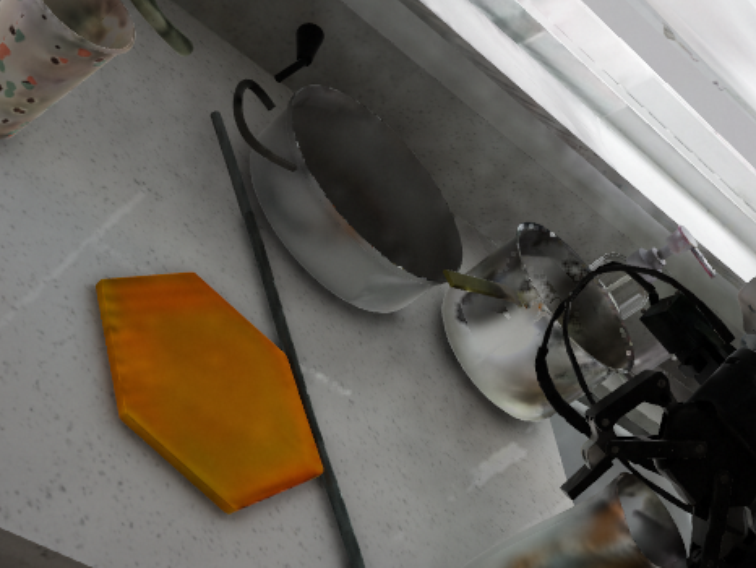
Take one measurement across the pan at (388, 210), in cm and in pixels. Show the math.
True span ≈ 20.1 cm
Edges: (285, 109), (419, 296)
Span in pixels = sqrt((419 - 285)^2 + (296 - 109)^2) = 230 px
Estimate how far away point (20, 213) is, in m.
0.790
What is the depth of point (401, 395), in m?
1.012
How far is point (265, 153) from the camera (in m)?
0.970
